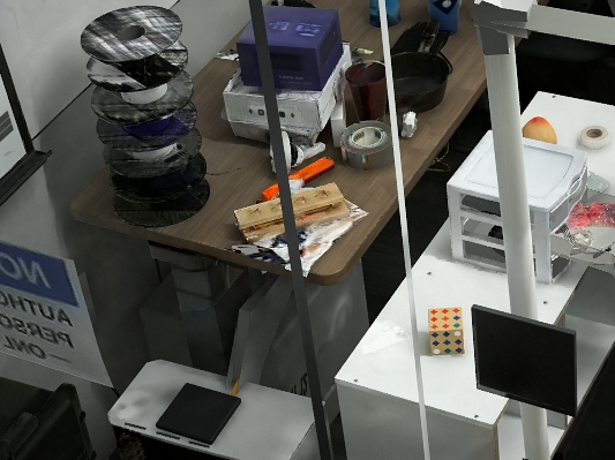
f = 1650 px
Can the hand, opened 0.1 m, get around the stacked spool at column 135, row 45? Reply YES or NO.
NO
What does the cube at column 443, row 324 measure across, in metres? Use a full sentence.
The width of the cube at column 443, row 324 is 0.06 m.
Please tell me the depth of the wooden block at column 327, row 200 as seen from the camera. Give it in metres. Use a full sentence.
In camera coordinates, the wooden block at column 327, row 200 has a depth of 3.28 m.
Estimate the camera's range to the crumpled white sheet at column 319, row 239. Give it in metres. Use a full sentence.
From the lens, the crumpled white sheet at column 319, row 239 is about 3.26 m away.
